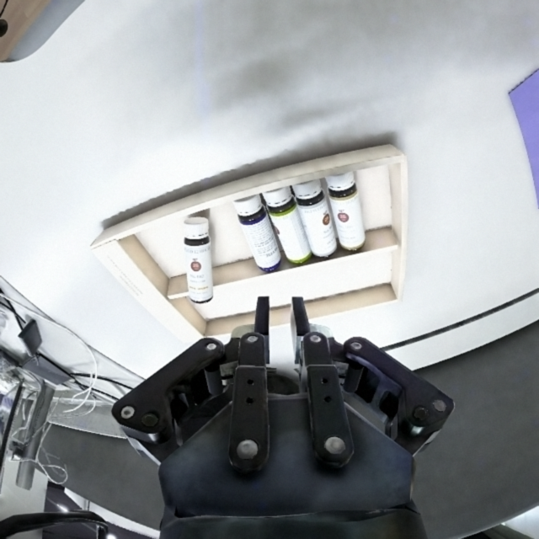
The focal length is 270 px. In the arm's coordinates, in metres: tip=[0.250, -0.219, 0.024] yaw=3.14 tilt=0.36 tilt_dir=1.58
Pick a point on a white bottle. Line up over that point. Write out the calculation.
White bottle: at (200, 294)
Where the gripper would land: (276, 229)
Error right in the image ≈ -0.070 m
Error up in the image ≈ -0.054 m
Image right, in the arm's axes = (cos(yaw), sin(yaw)) = (cos(3.14), sin(3.14)) = (-1.000, 0.002)
Image up, in the arm's axes = (-sin(yaw), cos(yaw)) = (-0.002, -1.000)
Move = error right * image right + error up * image up = -0.070 * (-1.000, 0.002) + (-0.054) * (-0.002, -1.000) = (0.070, 0.054) m
New position = tip + move = (0.250, -0.219) + (0.070, 0.054) = (0.320, -0.165) m
Distance to move = sqrt(0.070^2 + 0.054^2) = 0.088 m
Lined up to begin with (within 0.02 m)? 0.088 >= 0.02, so no
